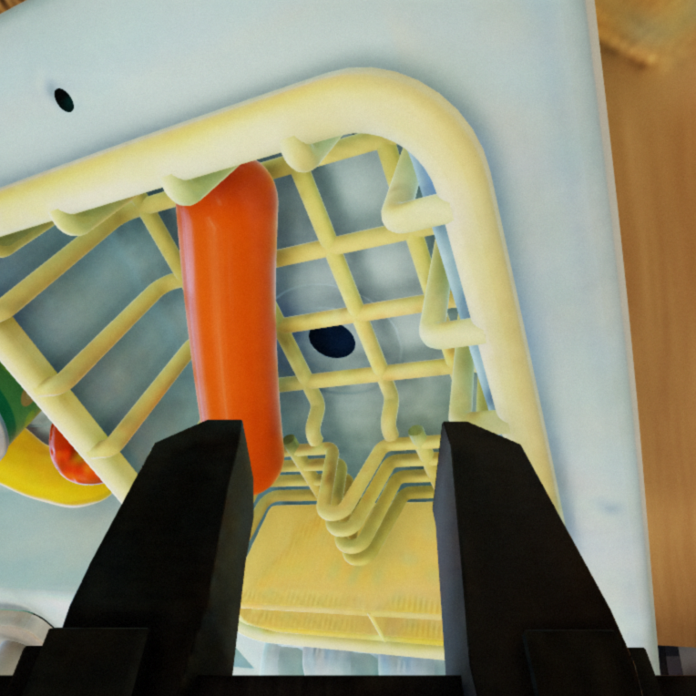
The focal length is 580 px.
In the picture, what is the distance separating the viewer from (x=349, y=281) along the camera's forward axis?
17.1cm

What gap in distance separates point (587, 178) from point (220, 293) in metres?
0.093

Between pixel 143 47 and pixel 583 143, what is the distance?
0.074 m

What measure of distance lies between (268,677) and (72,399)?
0.370 feet

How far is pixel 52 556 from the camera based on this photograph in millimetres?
276

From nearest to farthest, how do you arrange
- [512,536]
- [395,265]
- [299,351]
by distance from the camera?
[512,536] → [395,265] → [299,351]

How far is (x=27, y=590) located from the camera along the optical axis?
0.871ft

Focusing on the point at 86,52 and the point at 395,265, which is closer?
the point at 86,52

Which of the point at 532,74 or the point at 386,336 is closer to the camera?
the point at 532,74

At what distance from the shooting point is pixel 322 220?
0.160m

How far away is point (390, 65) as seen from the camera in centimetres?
9.0

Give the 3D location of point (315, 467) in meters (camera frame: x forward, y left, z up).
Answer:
(0.209, 0.012, -0.043)

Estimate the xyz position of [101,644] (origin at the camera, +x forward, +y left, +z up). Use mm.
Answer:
(69, 29, -35)

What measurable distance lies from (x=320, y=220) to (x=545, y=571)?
0.110 meters

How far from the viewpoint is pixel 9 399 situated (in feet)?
0.612

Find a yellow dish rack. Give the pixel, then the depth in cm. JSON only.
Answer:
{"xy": [314, 590], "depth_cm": 19.9}

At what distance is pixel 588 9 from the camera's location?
0.083 m

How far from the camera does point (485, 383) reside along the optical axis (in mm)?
125
